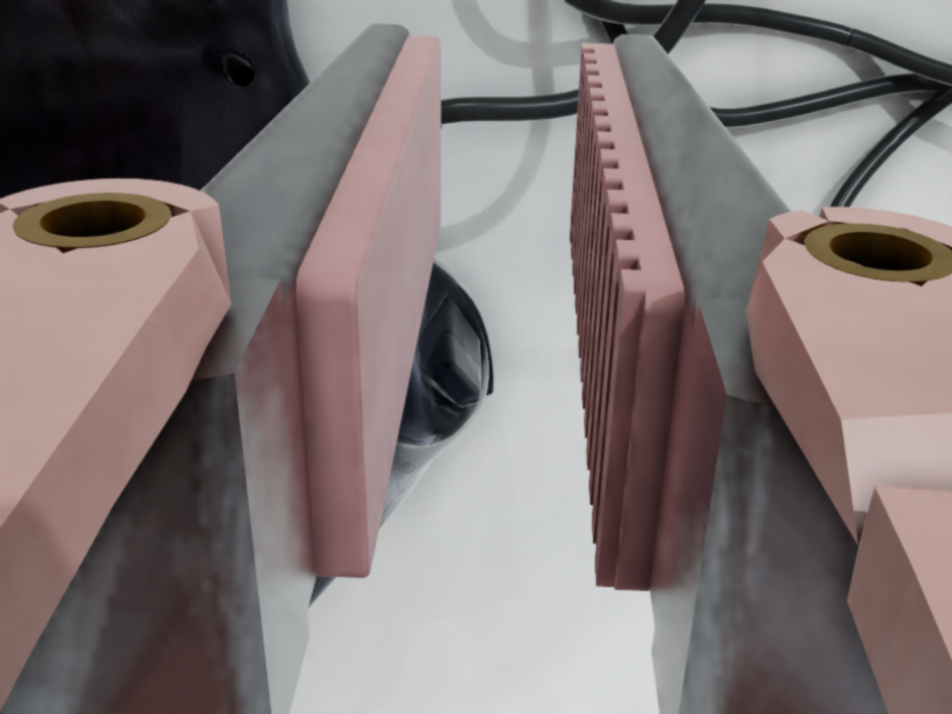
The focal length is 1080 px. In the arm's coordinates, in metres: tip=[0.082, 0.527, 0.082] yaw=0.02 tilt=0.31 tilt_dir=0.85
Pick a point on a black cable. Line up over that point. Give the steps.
Black cable: pixel (614, 14)
Going straight down, the gripper lands at: (425, 109)
Error right in the image ≈ 0.037 m
Error up in the image ≈ 0.016 m
Image right, in the arm's axes = (cos(yaw), sin(yaw)) = (cos(0.02), sin(0.02)) = (1.000, 0.020)
Image up, in the arm's axes = (-sin(yaw), cos(yaw)) = (-0.020, 1.000)
Move = error right × image right + error up × image up = 0.037 × (1.000, 0.020) + 0.016 × (-0.020, 1.000) = (0.037, 0.017) m
Target = tip + move = (0.082, 0.527) + (0.037, 0.017) = (0.119, 0.544) m
Length of the move = √(0.037² + 0.017²) = 0.041 m
Lined up before the move (within 0.02 m)? 0.041 ≥ 0.02, so no
